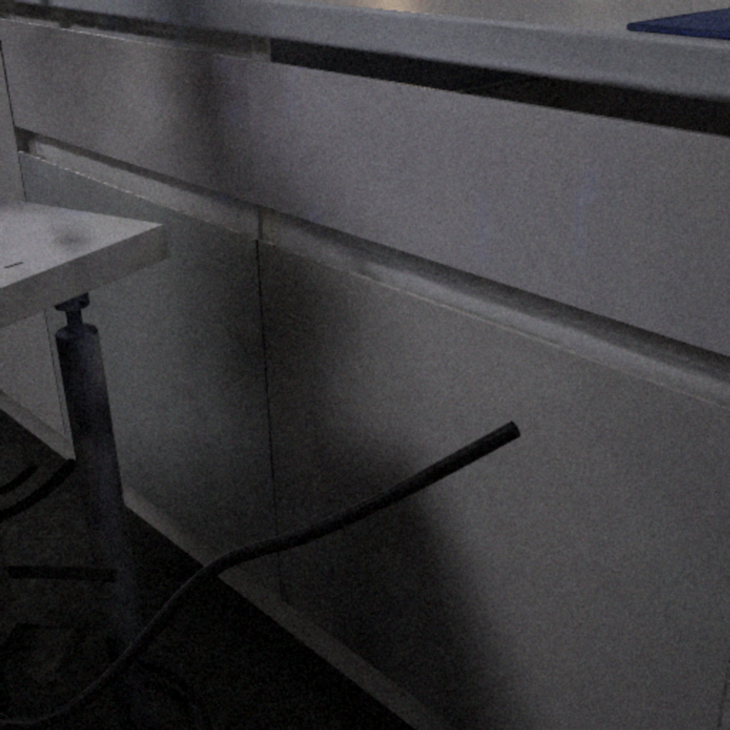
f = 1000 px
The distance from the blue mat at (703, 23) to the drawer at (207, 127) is 23.4 inches.
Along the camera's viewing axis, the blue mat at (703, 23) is 27.6 inches out.
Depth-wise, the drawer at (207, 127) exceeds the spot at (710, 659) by 12.1 inches.
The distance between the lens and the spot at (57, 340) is 33.2 inches.
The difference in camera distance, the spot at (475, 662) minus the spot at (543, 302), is 7.7 inches.
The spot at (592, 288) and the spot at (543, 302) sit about 2.9 inches from each other.
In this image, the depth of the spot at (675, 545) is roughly 31.9 inches.
